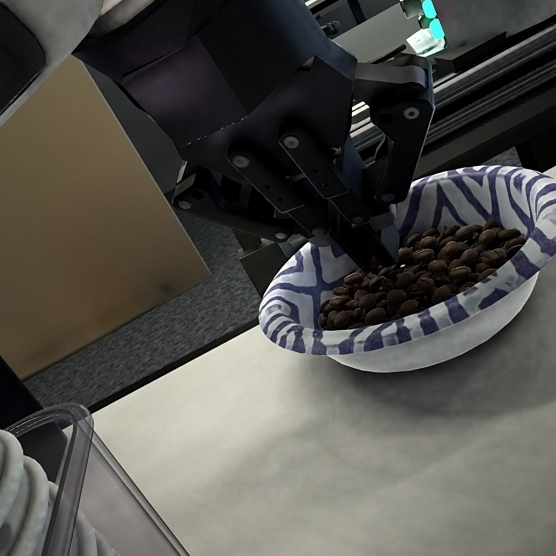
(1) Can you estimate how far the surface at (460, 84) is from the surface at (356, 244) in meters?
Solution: 0.284 metres
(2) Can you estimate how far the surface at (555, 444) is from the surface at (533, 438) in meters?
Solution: 0.008 metres
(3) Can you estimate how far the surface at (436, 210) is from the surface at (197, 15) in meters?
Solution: 0.198 metres
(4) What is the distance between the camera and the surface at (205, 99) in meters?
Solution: 0.207 metres
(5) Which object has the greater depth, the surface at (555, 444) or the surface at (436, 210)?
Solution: The surface at (436, 210)
